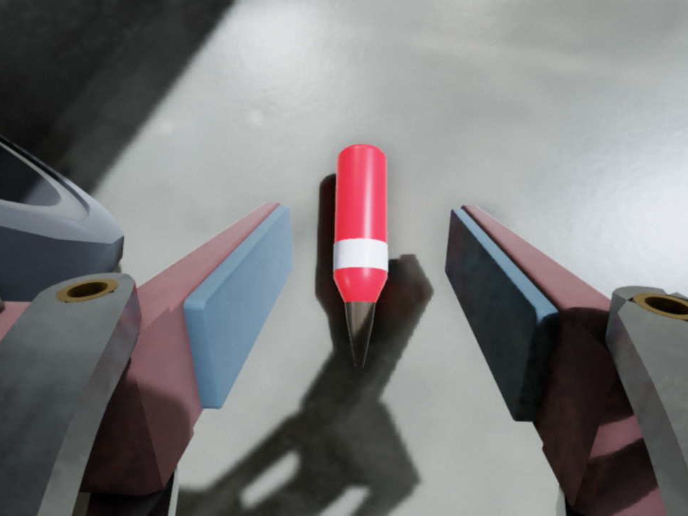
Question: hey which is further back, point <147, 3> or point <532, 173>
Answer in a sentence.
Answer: It would be point <147, 3>.

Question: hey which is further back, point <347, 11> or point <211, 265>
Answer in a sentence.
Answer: It would be point <347, 11>.

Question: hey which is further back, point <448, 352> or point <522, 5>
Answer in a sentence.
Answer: It would be point <522, 5>.

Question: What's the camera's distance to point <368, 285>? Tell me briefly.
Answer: Approximately 4.5 in.

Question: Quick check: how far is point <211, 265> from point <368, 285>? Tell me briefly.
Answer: About 2.3 in, straight-line.

